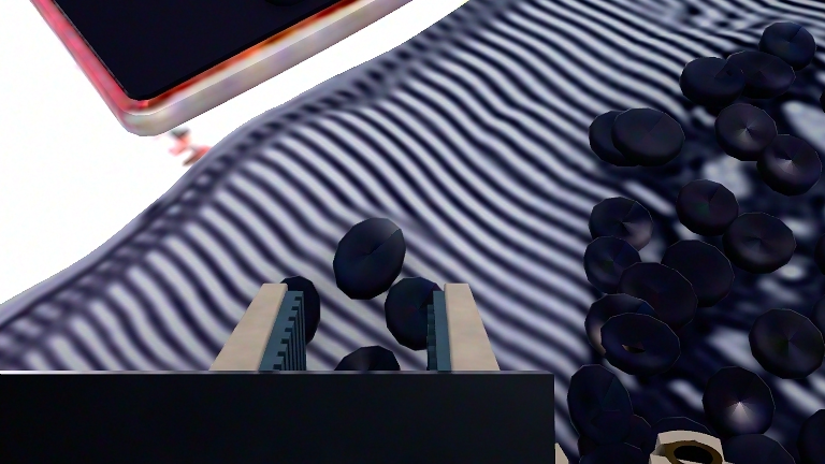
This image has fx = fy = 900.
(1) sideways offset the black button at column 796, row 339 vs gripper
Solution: 3.2 inches to the right.
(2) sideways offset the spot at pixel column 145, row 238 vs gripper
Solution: 1.9 inches to the left.
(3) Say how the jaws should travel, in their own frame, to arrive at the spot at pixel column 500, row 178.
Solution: 1.1 inches to the right / 0.6 inches up / 2.3 inches forward.
